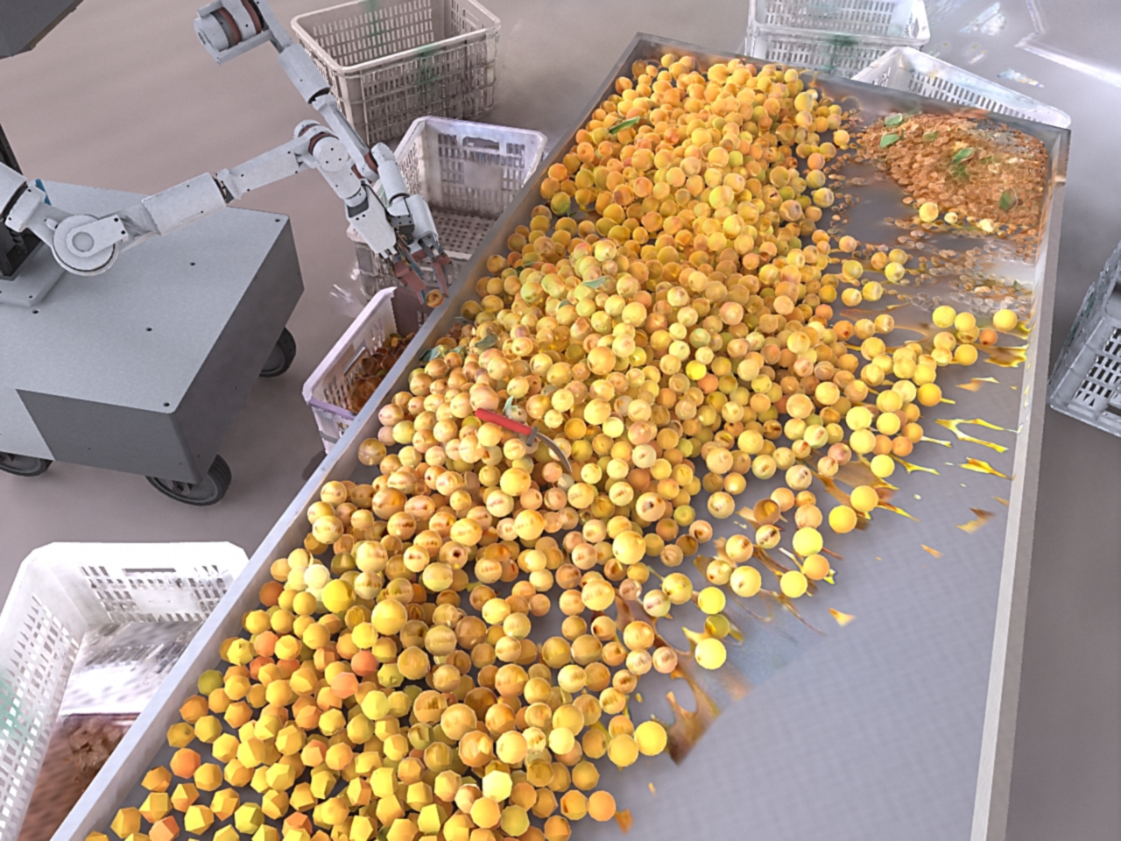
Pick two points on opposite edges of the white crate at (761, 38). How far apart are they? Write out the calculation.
Physical size ≈ 52.7 cm
Edge pixels: (745, 39), (929, 39)
Size in the image = 929 − 745 = 184 px
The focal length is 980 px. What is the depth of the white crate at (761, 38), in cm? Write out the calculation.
Distance = focal length × physical size ÷ size in the image = 980 × 52.7 ÷ 184 = 280.7 cm
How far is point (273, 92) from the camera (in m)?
3.031
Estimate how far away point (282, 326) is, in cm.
204.6
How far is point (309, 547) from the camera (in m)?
1.444
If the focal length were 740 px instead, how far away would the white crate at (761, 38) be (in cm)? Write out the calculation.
Distance = focal length × physical size ÷ size in the image = 740 × 52.7 ÷ 184 = 211.9 cm
